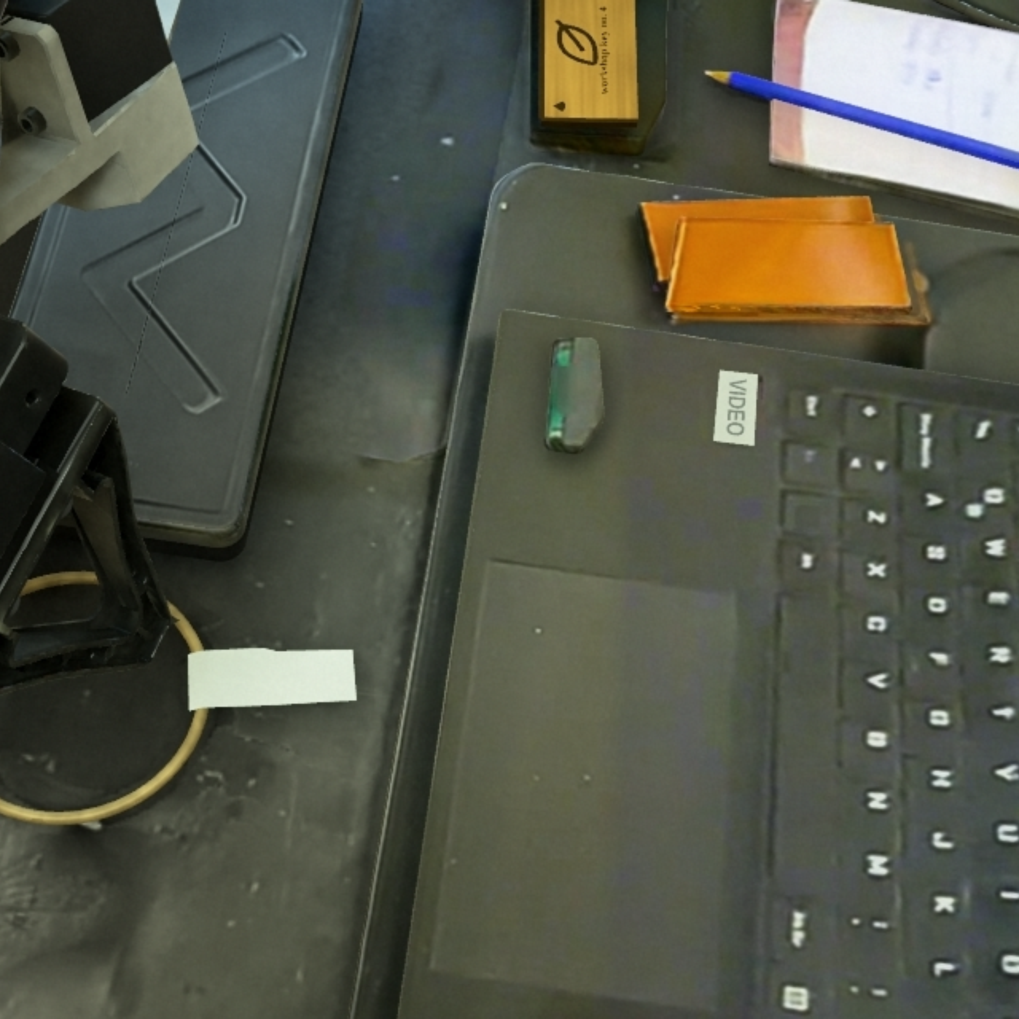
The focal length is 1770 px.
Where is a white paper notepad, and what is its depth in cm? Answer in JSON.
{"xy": [933, 74], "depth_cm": 68.9}
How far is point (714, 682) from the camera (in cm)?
51.6
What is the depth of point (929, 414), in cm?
57.1
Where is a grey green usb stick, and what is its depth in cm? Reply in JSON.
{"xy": [567, 424], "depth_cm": 54.7}
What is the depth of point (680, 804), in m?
0.496
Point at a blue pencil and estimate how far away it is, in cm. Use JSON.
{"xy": [750, 81], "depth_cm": 67.4}
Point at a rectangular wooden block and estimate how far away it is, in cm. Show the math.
Location: (594, 97)
Endpoints: (538, 63), (636, 63)
Size in the image = 636 - 538 = 98 px
Actual size ≈ 3.8 cm
Distance = focal length * actual size / size in the image = 1770 * 3.8 / 98 = 68.6 cm
